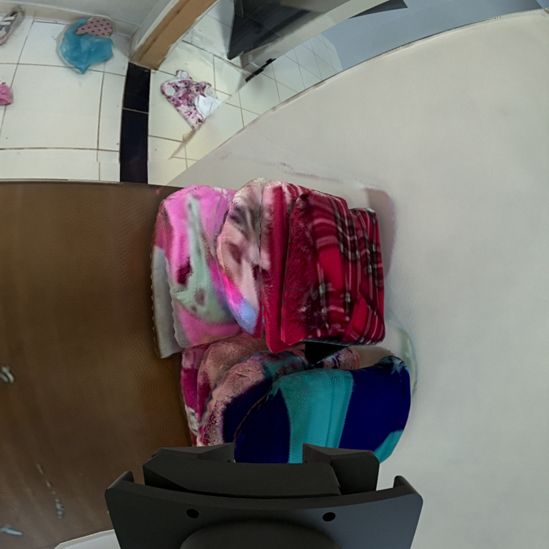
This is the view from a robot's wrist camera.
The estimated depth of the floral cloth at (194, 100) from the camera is 1144 millimetres.
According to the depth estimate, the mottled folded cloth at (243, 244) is 229 millimetres from the camera.
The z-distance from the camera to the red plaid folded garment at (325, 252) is 216 millimetres.
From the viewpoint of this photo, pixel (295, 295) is 200 millimetres away.
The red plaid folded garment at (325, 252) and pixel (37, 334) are 267 millimetres apart.
